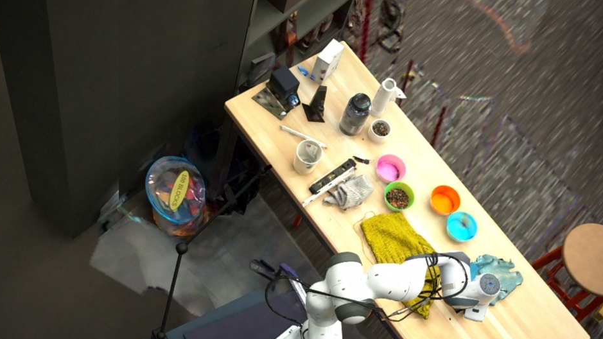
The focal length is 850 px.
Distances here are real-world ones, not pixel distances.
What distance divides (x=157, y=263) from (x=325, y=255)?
2.652 ft

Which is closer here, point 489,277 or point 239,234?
point 489,277

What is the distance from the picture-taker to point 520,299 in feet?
10.394

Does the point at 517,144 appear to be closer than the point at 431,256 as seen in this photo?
No

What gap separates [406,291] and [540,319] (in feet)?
2.836

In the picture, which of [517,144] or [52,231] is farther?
[517,144]

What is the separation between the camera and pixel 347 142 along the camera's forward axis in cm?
333.0

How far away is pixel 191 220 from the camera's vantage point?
3.845 meters

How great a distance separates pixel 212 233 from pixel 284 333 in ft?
3.499

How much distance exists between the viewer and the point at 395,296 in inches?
99.42

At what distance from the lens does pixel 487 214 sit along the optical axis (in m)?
3.303

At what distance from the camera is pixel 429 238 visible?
321.0 centimetres

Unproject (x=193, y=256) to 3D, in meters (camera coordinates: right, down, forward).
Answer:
(-0.509, 0.410, 4.016)

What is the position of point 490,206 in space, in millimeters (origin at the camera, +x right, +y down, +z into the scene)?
(985, 193, 4445)

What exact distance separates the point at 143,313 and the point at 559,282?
2075mm

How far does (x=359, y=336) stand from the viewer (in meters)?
3.986

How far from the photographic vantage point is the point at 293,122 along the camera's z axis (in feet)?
10.907
